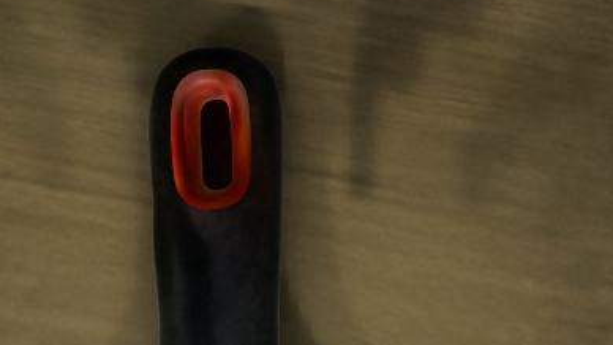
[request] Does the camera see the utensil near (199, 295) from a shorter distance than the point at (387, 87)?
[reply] yep
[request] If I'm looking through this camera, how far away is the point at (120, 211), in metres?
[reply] 0.132 m
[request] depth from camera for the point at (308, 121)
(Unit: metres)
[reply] 0.141 m
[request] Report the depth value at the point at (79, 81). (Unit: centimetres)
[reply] 13.4 cm
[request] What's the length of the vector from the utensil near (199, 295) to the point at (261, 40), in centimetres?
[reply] 8.2 cm
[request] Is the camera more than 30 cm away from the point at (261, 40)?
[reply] nope
